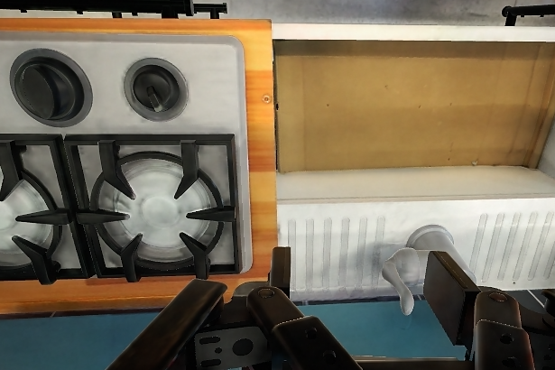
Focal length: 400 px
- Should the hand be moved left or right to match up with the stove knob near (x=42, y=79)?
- I'm going with left.
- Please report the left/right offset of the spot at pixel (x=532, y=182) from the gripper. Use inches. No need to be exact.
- That's 10 inches to the right.
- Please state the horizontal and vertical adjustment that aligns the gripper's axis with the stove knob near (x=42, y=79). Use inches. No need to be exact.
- Shift 8 inches to the left and 3 inches up.
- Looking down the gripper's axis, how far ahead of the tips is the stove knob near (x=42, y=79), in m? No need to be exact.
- The stove knob near (x=42, y=79) is 0.15 metres ahead.
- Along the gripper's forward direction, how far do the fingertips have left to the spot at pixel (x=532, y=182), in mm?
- About 277 millimetres, forward only.
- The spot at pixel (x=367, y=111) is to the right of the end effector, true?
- Yes.
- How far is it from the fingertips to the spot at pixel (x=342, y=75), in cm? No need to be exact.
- About 31 centimetres straight-line.
